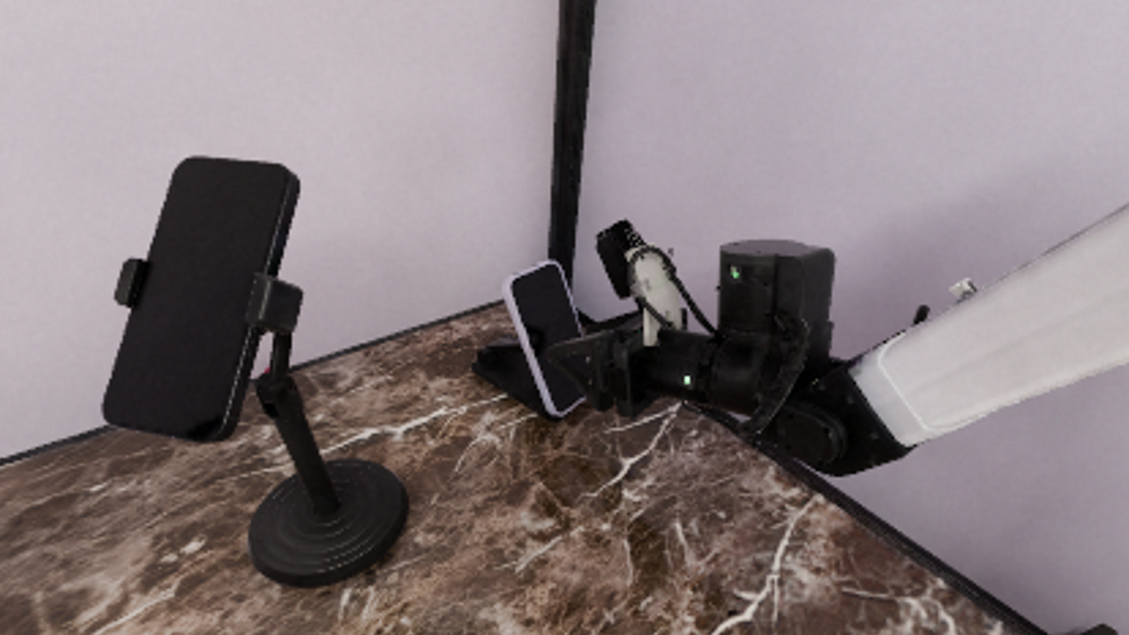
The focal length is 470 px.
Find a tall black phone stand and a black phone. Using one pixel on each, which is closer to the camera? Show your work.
Tall black phone stand: pixel (317, 530), depth ~ 35.8 cm
Black phone: pixel (203, 211), depth ~ 24.5 cm
Compare the depths: 24.5 < 35.8
Closer: black phone
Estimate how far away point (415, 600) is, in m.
0.35
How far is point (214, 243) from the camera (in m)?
0.24
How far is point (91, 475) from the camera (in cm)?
38.9
